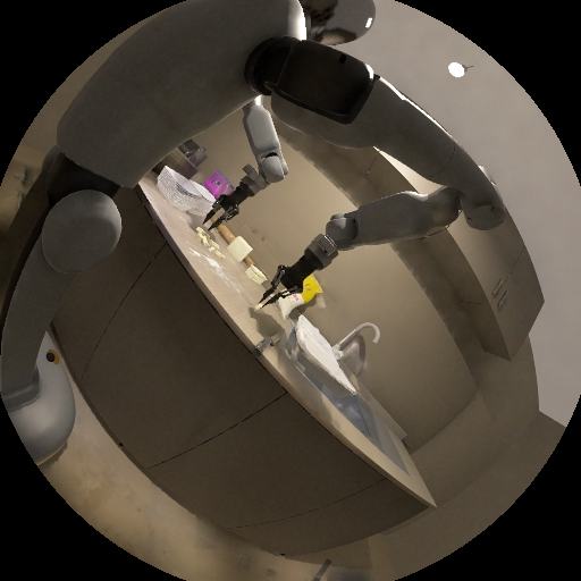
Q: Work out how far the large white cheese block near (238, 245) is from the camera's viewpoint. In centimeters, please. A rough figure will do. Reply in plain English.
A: The depth is 94 cm.
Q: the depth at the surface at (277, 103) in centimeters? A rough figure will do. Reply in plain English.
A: Somewhere near 18 cm.
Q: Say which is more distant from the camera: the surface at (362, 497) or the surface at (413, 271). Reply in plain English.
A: The more distant is the surface at (413, 271).
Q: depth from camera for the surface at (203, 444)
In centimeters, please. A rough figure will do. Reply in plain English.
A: Maybe 49 cm.
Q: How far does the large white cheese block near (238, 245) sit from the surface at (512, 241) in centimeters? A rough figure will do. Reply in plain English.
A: The distance is about 147 cm.
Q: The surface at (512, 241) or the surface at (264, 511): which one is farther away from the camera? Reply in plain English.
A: The surface at (512, 241) is the more distant one.
